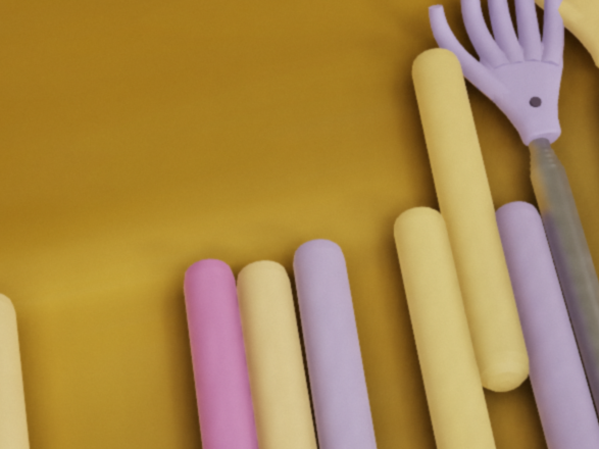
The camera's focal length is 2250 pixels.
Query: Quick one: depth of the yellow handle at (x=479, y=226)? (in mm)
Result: roughly 555 mm
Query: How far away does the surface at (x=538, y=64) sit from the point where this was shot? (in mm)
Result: roughly 594 mm
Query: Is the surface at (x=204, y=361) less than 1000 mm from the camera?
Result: yes
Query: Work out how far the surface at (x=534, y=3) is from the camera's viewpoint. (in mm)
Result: roughly 610 mm
